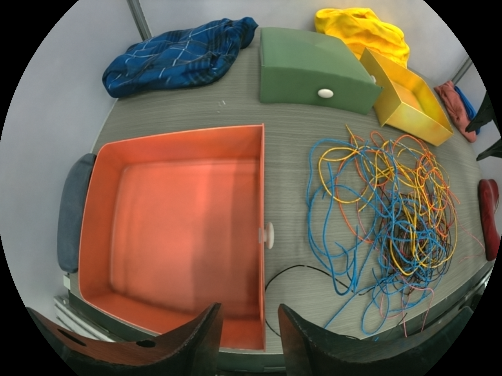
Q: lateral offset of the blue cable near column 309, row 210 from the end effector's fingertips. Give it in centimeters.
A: Right by 6.5 cm
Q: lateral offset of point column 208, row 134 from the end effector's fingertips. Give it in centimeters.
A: Left by 4.0 cm
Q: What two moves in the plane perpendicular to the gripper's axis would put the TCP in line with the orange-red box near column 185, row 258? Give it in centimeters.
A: Left by 7.2 cm / down by 2.8 cm
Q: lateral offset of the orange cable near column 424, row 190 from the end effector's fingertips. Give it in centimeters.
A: Right by 23.7 cm
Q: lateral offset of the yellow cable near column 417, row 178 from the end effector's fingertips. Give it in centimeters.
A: Right by 21.5 cm
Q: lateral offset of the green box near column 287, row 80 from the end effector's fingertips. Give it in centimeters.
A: Right by 4.9 cm
